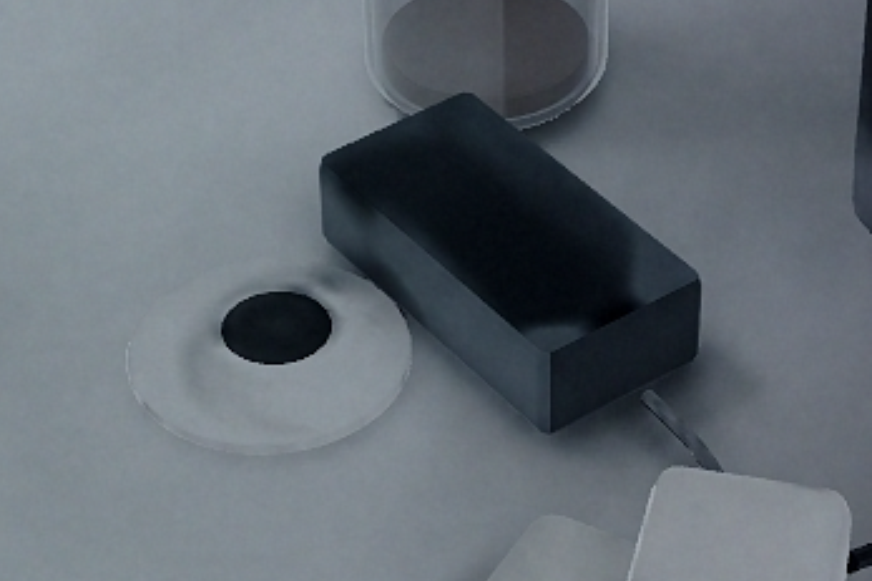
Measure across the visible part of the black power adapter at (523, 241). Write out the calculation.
Real size ≈ 5.6 cm
Endpoints: (436, 339), (579, 179)
Size in pixels = √((579 − 436)² + (339 − 179)²) = 215 px
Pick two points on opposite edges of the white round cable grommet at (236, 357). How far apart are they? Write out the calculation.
Real size ≈ 7.4 cm
Endpoints: (126, 357), (412, 357)
Size in pixels = 412 − 126 = 286 px
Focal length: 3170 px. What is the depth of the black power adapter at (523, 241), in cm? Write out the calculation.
Depth = focal length × real size / size in pixels = 3170 × 5.6 / 215 = 82.6 cm
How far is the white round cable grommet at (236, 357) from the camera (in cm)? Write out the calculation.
Depth = focal length × real size / size in pixels = 3170 × 7.4 / 286 = 82.0 cm
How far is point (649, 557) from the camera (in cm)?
68.4
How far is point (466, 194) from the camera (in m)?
0.826
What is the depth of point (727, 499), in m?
0.695
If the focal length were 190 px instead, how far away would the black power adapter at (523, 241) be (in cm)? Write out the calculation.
Depth = focal length × real size / size in pixels = 190 × 5.6 / 215 = 4.9 cm
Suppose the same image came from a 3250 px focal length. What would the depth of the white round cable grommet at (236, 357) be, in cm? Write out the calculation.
Depth = focal length × real size / size in pixels = 3250 × 7.4 / 286 = 84.1 cm
